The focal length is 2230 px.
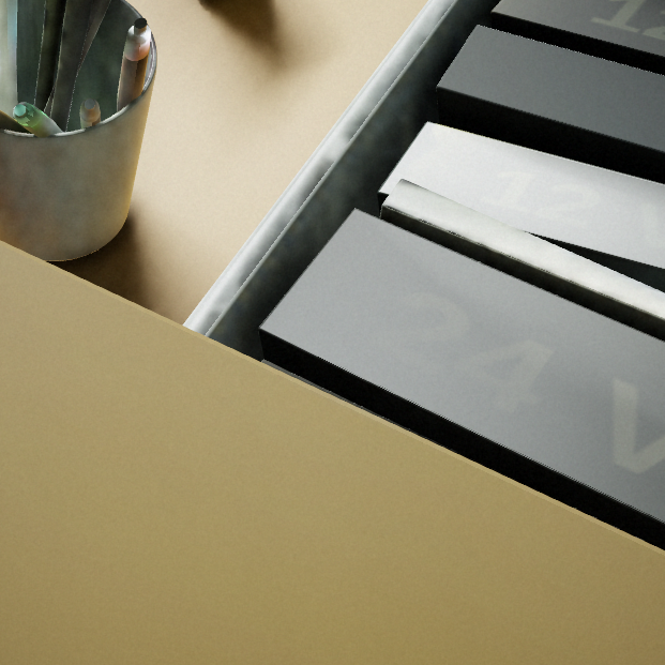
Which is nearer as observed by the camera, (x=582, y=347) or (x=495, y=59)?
(x=582, y=347)

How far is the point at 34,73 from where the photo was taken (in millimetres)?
834

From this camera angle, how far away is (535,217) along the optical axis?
669 mm

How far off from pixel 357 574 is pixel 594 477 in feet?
0.642

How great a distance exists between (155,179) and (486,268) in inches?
9.64

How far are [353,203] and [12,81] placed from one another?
0.560 feet

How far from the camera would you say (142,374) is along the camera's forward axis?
0.432 meters

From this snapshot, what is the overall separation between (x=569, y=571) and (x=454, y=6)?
0.347 metres

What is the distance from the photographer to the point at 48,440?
42.1 centimetres

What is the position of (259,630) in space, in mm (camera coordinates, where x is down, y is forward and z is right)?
(53, 399, -13)

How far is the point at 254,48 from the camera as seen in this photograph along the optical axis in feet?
2.975

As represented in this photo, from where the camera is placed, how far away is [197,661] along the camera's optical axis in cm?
39.5

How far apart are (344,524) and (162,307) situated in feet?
1.379

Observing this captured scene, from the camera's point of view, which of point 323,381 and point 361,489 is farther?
point 323,381

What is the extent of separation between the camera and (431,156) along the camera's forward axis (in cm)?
69.2

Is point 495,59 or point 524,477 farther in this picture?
point 495,59

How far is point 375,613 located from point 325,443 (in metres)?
0.038

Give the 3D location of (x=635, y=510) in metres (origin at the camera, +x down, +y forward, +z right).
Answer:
(0.047, 0.583, 0.079)

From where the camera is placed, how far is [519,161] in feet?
2.249

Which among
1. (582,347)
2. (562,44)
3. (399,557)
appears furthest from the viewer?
(562,44)

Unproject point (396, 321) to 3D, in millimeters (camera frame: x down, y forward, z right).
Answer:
(-3, 640, 18)

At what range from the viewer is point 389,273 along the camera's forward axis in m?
0.654

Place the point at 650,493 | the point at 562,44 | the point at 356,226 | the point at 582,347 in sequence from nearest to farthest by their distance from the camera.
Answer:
the point at 650,493 < the point at 582,347 < the point at 356,226 < the point at 562,44
